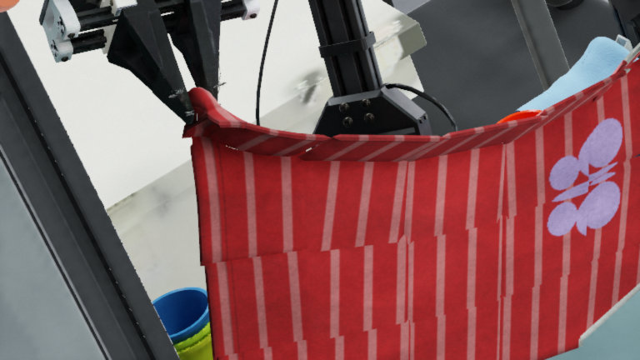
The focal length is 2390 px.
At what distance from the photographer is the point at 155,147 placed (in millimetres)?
2579

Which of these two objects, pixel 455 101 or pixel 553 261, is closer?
pixel 553 261

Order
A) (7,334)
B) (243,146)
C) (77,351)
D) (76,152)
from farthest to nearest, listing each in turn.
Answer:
(243,146) > (7,334) > (77,351) > (76,152)

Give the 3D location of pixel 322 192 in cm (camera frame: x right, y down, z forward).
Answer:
(0.2, 0.8, 165.9)

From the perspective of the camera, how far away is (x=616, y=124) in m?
1.767

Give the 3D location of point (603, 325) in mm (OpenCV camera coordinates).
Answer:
(239, 122, 2007)

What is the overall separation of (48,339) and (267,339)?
1.757ft

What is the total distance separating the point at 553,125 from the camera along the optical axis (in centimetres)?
172.7

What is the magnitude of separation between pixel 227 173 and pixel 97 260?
0.879 meters

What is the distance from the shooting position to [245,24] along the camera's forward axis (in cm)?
274.2

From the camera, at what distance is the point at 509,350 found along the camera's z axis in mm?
1798

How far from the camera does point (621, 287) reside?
1844 mm

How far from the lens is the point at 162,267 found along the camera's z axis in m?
2.572

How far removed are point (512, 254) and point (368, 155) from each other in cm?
17.7

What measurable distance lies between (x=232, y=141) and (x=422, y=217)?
0.555 feet

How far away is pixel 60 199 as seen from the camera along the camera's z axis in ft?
2.432

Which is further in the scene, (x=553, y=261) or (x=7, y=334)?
(x=553, y=261)

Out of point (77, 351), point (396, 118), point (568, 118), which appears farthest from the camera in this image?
point (396, 118)

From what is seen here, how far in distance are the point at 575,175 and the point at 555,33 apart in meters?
0.987

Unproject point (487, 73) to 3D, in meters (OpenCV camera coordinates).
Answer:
(0.208, -0.133, 2.975)

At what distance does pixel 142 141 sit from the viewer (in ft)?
8.529

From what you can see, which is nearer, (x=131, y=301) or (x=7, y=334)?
(x=131, y=301)

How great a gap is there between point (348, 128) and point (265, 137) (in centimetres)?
46.9
